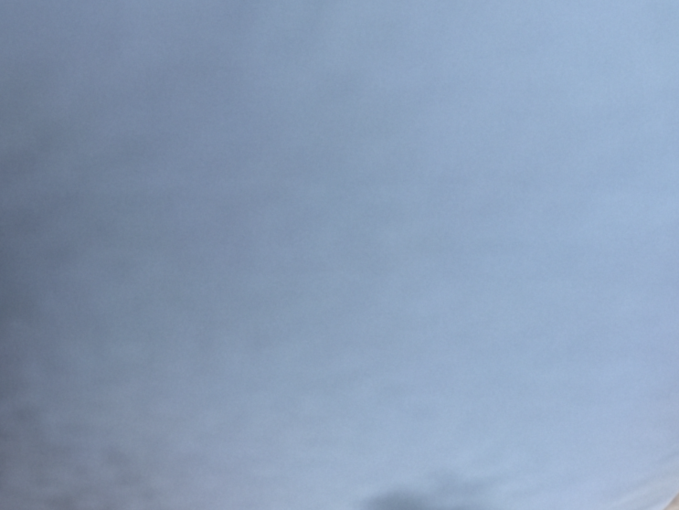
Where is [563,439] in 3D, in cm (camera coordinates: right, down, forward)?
(1.7, 1.4, 6.2)

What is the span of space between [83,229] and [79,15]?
0.045 ft

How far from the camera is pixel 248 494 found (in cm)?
6.8

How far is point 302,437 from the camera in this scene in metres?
0.062

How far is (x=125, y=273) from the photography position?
0.050m

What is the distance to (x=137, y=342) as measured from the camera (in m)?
0.055

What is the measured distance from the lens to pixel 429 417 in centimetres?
6.1

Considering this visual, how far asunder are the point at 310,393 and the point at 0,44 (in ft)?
0.104

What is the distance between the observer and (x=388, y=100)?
43mm

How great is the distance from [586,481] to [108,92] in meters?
0.048

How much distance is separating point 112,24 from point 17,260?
1.8 cm

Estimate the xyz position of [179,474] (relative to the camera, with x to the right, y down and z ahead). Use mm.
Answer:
(-14, 19, 66)

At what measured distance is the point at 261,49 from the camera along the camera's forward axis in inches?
1.59

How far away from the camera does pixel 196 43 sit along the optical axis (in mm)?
40

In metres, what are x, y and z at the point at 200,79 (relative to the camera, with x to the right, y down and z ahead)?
(-0.007, -0.009, 0.041)

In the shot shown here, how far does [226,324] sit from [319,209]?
12mm

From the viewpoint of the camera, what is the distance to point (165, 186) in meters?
0.046
